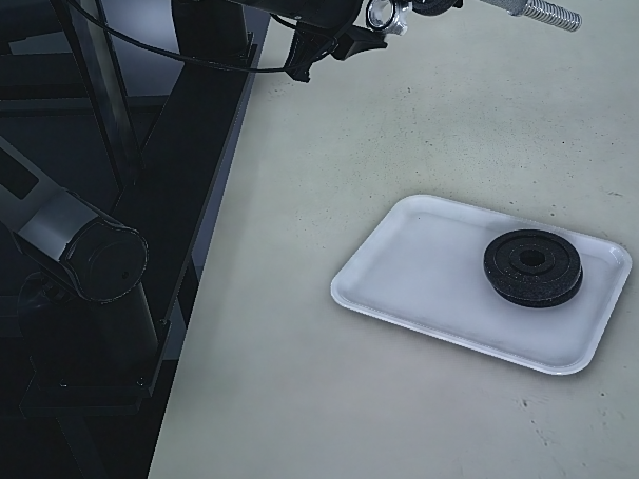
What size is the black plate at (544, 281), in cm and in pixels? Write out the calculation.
Actual size ≈ 9.4 cm
Edges: (482, 264), (581, 264)
Size in the image = 581 - 482 = 99 px
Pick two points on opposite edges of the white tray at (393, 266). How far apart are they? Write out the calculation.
Actual size ≈ 26.3 cm
Edges: (367, 239), (609, 317)
Size in the image = √((609 - 367)² + (317 - 239)²) = 254 px
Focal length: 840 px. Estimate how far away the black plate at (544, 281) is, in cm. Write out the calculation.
Depth = focal length · actual size / size in the image = 840 · 9.4 / 99 = 79.8 cm
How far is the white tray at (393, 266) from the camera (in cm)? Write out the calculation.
Depth = focal length · actual size / size in the image = 840 · 26.3 / 254 = 87.0 cm
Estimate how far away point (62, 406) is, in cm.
69.8
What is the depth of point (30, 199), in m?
0.58
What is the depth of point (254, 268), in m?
0.88
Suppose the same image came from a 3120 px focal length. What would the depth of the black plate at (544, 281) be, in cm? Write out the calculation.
Depth = focal length · actual size / size in the image = 3120 · 9.4 / 99 = 296.2 cm
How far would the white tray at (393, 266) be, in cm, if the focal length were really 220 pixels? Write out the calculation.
Depth = focal length · actual size / size in the image = 220 · 26.3 / 254 = 22.8 cm
